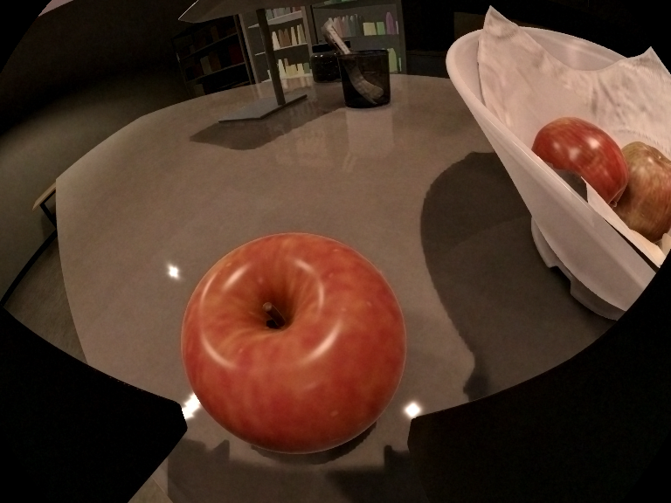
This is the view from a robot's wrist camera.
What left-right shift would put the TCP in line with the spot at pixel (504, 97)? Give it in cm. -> right by 15.3 centimeters
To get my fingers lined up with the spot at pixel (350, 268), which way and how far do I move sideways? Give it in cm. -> right by 1.9 centimeters
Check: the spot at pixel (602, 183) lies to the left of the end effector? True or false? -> false
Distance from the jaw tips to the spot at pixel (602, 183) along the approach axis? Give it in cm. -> 3.0 centimeters
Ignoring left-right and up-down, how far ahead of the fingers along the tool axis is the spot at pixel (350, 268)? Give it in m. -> 0.014 meters
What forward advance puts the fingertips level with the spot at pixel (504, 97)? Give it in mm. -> 101 millimeters
